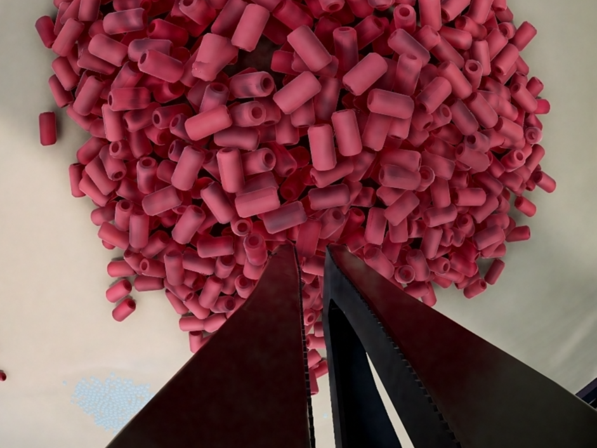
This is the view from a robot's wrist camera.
Check whether the end effector's approach axis comes within 30mm of the spot at pixel (290, 84).
=> no
From the fingertips, how far forward (along the gripper axis) is the red cylinder located at (450, 11)?
=> Estimated 20mm.
How far left or right should I steer the arm to line up with the red cylinder located at (450, 11)?
=> It comes to 37mm right.
Side offset from my fingertips to the spot at pixel (94, 240)?
=> From here, 72mm left.
How far to go forward till I'm level with the spot at pixel (290, 84)?
=> Looks like 9mm.
